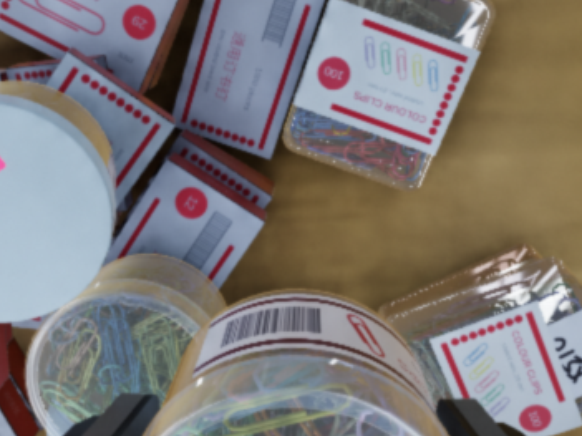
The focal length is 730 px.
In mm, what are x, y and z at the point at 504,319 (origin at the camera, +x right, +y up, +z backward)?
(68, -32, -233)

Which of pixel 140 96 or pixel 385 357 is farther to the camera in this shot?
pixel 140 96

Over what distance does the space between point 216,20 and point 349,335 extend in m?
0.147

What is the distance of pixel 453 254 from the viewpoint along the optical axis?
0.936ft

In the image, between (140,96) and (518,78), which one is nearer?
(140,96)

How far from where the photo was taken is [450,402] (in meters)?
0.142

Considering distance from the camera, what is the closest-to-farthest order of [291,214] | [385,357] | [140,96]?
[385,357]
[140,96]
[291,214]

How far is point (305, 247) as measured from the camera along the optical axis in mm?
287

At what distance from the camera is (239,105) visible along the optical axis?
25.7 centimetres

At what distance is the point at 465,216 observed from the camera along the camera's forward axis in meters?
0.280

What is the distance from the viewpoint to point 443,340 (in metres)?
0.236

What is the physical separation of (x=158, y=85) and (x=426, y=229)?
0.378 ft

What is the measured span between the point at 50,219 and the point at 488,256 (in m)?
0.170

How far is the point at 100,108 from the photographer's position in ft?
0.728

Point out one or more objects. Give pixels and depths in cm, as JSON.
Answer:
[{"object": "clear paper clip tub", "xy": [324, 334], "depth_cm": 13.2}, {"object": "carton", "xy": [130, 141], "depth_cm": 22.7}]

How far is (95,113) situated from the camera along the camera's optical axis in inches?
8.74

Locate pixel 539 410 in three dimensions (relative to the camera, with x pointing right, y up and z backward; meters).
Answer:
(0.083, -0.064, -0.243)
